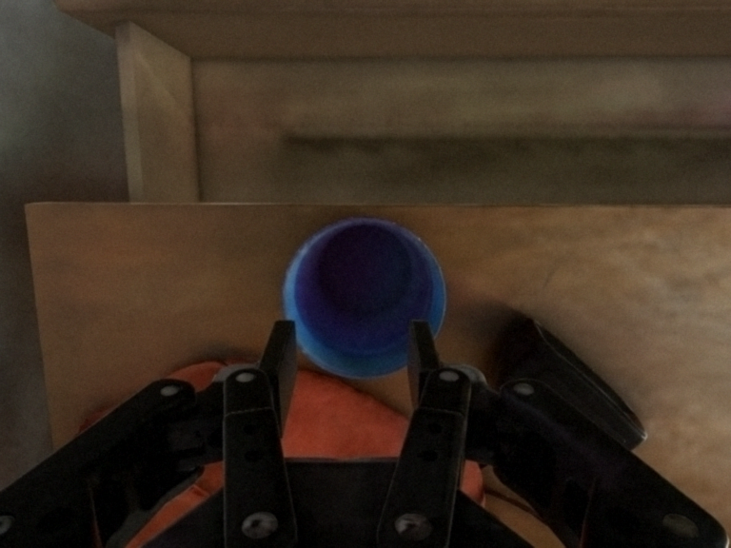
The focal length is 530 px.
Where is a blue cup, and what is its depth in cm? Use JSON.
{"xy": [364, 324], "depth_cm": 31.2}
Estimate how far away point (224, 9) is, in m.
0.374
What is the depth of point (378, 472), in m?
0.111
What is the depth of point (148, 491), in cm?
13.4
